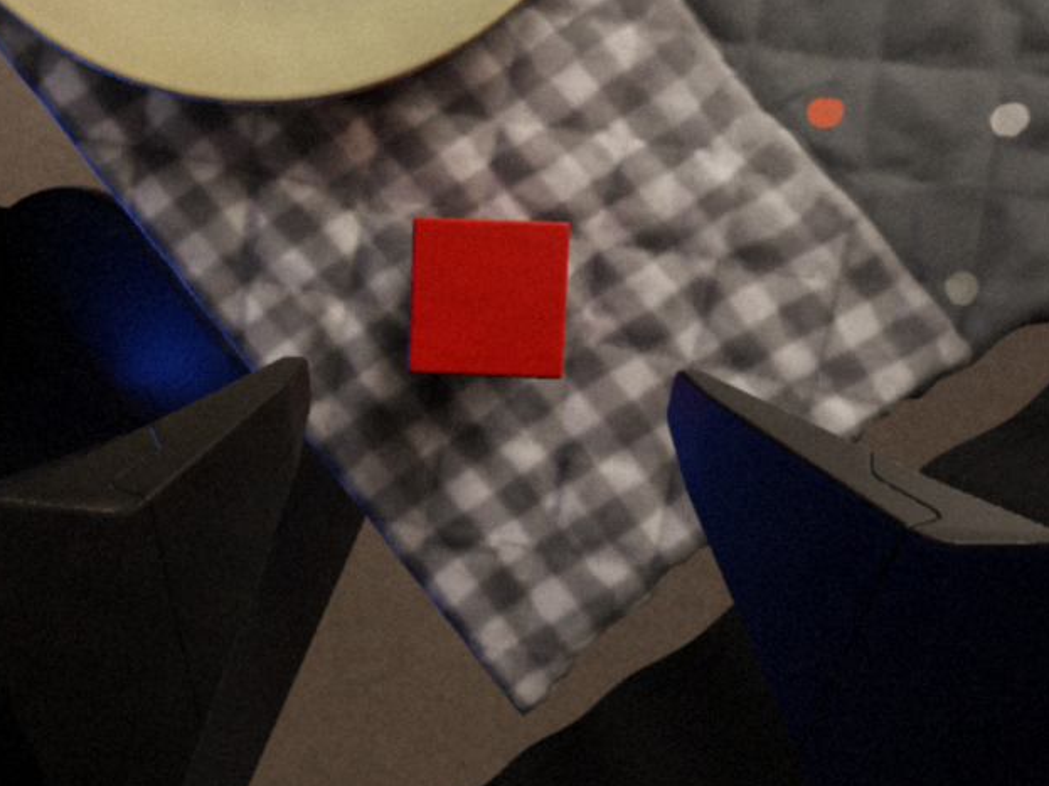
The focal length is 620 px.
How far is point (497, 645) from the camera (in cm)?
19.1
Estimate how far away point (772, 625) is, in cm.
8.2
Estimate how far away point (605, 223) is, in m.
0.182
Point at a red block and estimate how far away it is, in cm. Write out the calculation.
Location: (484, 275)
Edges: (485, 376), (491, 220)
Size in the image = sqrt((491 - 485)^2 + (376 - 220)^2) = 156 px
Physical size: about 3.2 cm
Distance from the camera = focal length * physical size / size in the image = 620 * 3.2 / 156 = 12.7 cm
